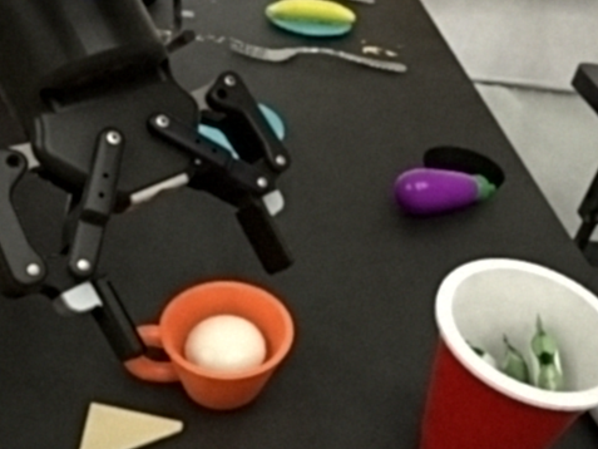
1. Please tell me the depth of pixel column 283, row 19 as seen from the camera. Report lengths in inches. Tell me briefly.
Pixel column 283, row 19 sits 29.6 in from the camera.
2. The purple toy eggplant at column 408, row 187 — depth? Report lengths in inches. Answer in a sentence.
In camera coordinates, the purple toy eggplant at column 408, row 187 has a depth of 17.9 in.
3. Check: pixel column 287, row 291 nearer than 30 in to camera? Yes or no?
yes
4. I'd like the distance from the camera to pixel column 55, row 395. Report lengths in inches. Answer in a sentence.
Pixel column 55, row 395 has a depth from the camera of 12.4 in.
5. I need to know: is the yellow toy banana at column 324, row 10 over 13 in from the camera? Yes or no?
yes
